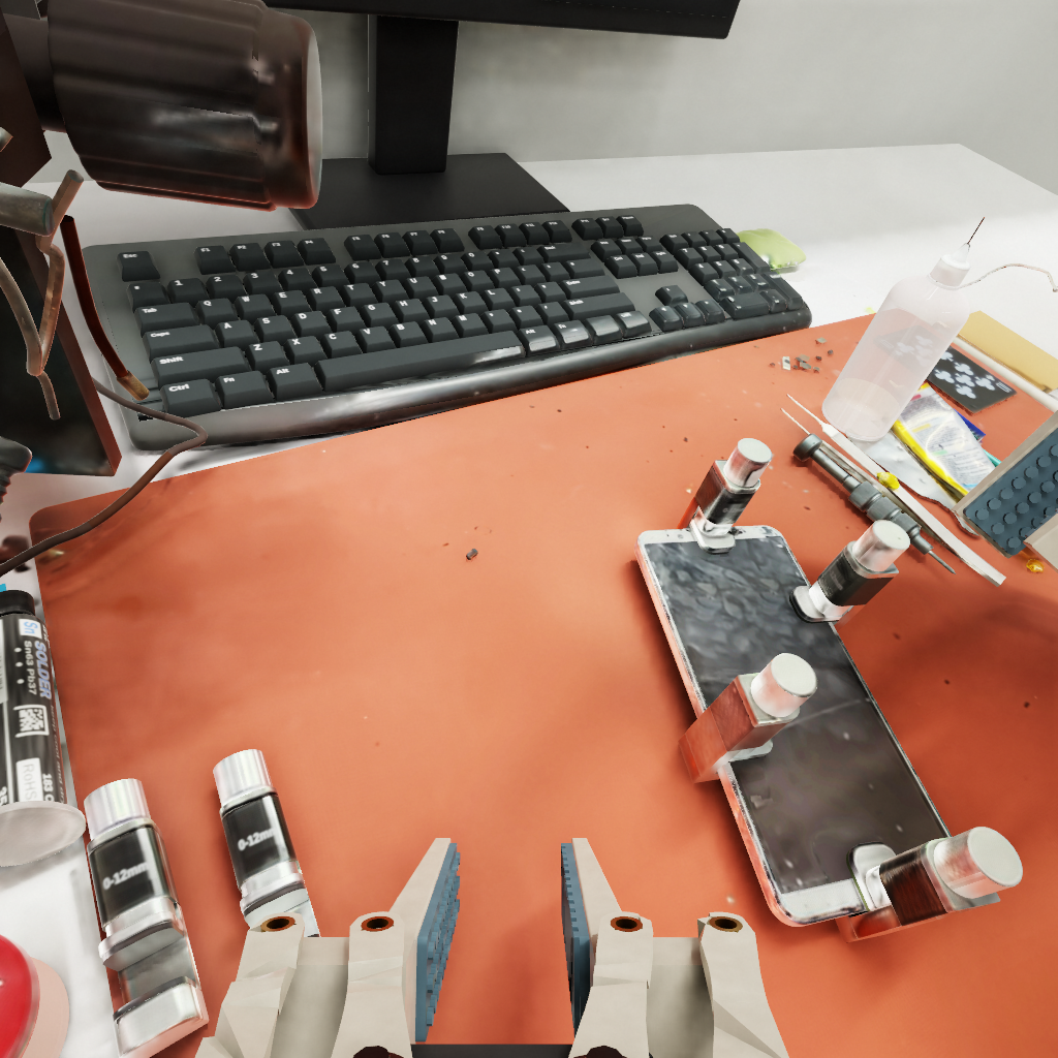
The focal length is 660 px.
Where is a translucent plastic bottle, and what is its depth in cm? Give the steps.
Position in the image: (871, 412)
Endpoints: (863, 334), (925, 378)
Apparent size = sqrt((925 - 863)^2 + (378 - 334)^2) = 76 px
Actual size ≈ 4.2 cm
Distance from the camera = focal length * actual size / apparent size = 660 * 4.2 / 76 = 36.5 cm
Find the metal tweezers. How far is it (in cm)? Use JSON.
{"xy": [891, 481], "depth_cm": 35.9}
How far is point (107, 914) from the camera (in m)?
0.171
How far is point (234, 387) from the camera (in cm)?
31.0
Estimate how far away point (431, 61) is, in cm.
45.9
